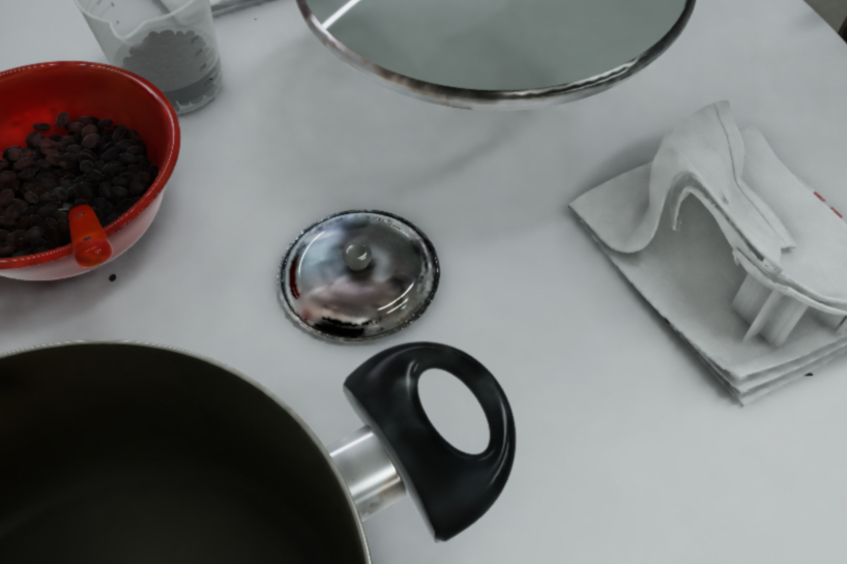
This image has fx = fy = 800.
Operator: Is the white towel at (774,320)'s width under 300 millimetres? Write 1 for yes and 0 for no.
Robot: 1
